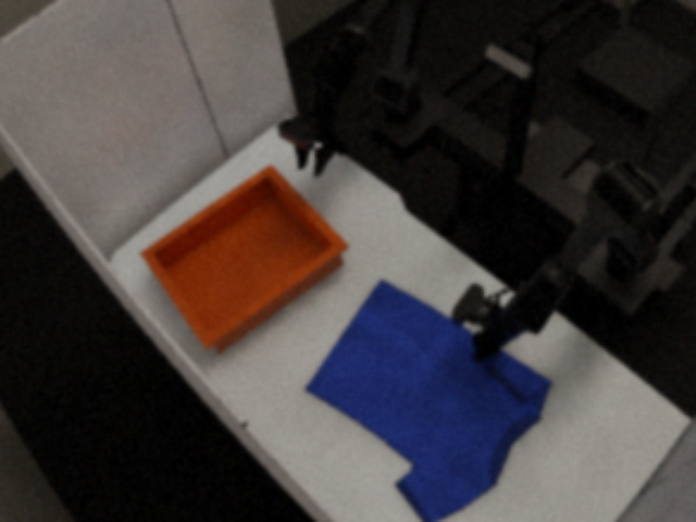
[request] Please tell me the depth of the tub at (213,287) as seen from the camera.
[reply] 139 cm.
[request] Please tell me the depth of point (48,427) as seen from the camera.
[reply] 202 cm.
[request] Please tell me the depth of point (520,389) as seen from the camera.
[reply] 119 cm.
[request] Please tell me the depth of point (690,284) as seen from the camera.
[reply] 204 cm.
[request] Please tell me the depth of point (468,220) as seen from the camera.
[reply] 201 cm.
